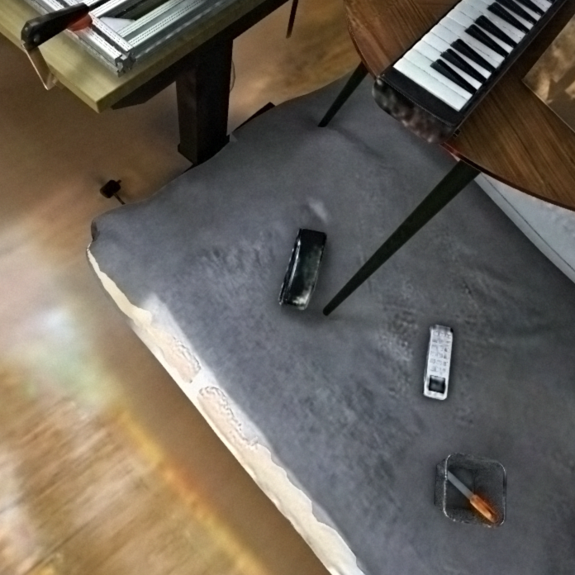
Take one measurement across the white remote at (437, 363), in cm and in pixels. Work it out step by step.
Real size ≈ 14.4 cm
Edges: (434, 398), (442, 325)
Apparent size = √((442 − 434)² + (398 − 325)²) = 73 px
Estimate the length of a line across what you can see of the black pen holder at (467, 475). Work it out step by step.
Real size ≈ 12.7 cm
Edges: (434, 483), (506, 495)
Apparent size = √((506 − 434)² + (495 − 483)²) = 73 px
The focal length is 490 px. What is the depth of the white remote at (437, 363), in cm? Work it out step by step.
Distance = focal length × real size / apparent size = 490 × 14.4 / 73 = 96.7 cm
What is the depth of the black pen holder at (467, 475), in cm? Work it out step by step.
Distance = focal length × real size / apparent size = 490 × 12.7 / 73 = 85.2 cm
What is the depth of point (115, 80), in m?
0.731
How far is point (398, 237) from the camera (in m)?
0.748
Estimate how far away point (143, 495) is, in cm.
116.9
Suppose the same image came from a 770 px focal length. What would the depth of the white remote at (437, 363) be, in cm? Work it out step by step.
Distance = focal length × real size / apparent size = 770 × 14.4 / 73 = 151.9 cm
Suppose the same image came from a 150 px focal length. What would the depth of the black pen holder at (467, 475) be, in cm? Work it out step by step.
Distance = focal length × real size / apparent size = 150 × 12.7 / 73 = 26.1 cm
